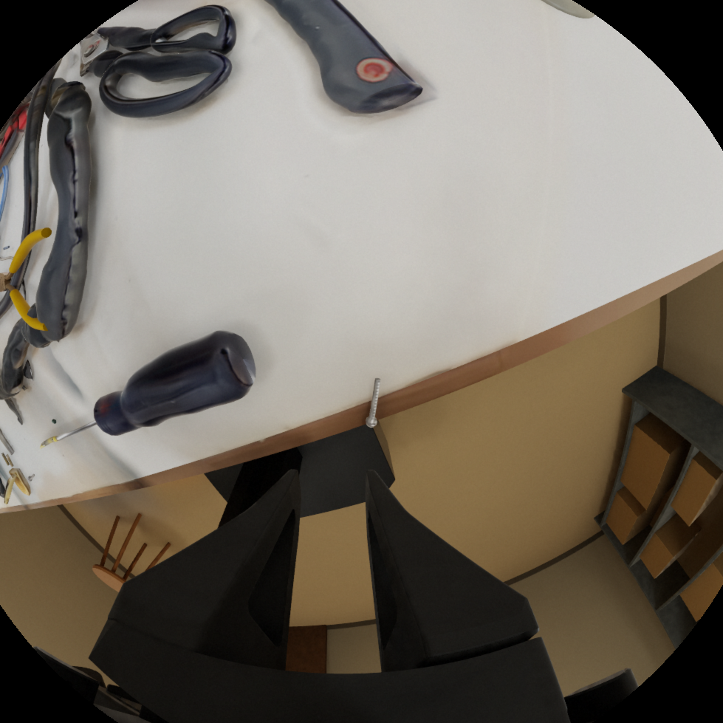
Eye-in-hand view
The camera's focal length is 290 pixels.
In camera coordinates, the wooden stool at 98,570 has a depth of 86.1 centimeters.
In camera coordinates, the navy handled screwdriver at 193,367 has a depth of 10.5 centimeters.
In camera coordinates, the yellow handled pliers at 33,322 has a depth of 9.0 centimeters.
In camera coordinates, the black handled scissors at 173,104 has a depth of 7.7 centimeters.
In camera coordinates, the spot at 204,493 has a depth of 121.1 centimeters.
In camera coordinates, the spot at 191,342 has a depth of 11.4 centimeters.
Along the optical axis, the spot at 392,449 is offset behind the spot at 218,390 by 103.9 centimeters.
